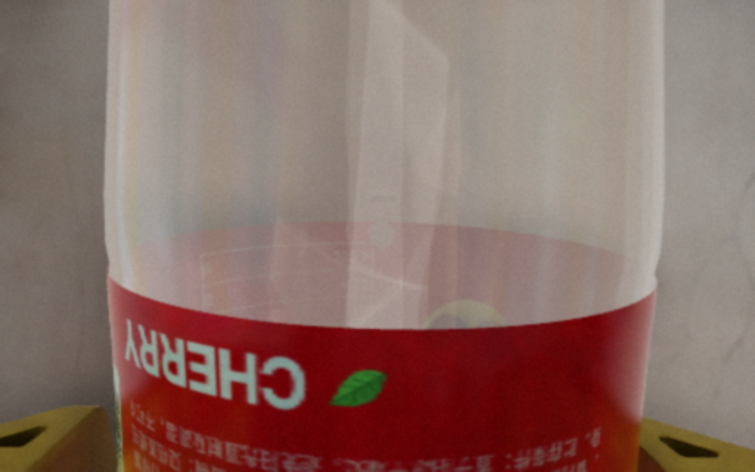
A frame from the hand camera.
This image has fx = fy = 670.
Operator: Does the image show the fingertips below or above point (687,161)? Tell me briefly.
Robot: In the image, the fingertips are below point (687,161).
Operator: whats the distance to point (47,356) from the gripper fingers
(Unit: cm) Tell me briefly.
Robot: Close to 5.9cm.
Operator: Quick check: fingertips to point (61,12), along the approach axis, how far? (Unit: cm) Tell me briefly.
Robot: 4.3cm along the approach axis.
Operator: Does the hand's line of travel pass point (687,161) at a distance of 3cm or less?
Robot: No.
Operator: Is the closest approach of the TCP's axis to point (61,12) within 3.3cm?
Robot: No.
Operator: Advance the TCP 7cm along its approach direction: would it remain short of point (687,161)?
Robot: No.
